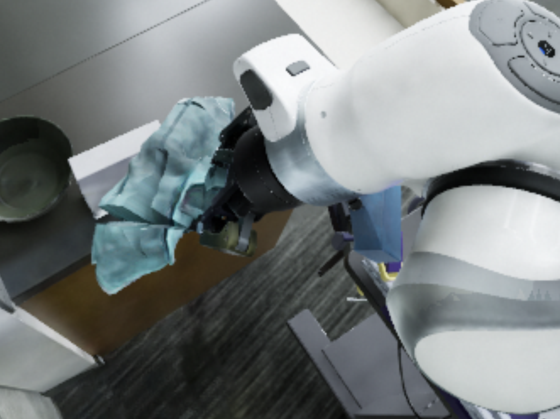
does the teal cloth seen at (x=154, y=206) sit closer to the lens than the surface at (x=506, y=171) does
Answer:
No.
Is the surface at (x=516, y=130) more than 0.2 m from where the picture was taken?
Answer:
Yes.
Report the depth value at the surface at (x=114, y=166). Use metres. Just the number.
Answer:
0.661
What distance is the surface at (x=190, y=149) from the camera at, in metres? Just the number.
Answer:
0.556
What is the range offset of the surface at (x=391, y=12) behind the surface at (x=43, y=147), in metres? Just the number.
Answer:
0.416
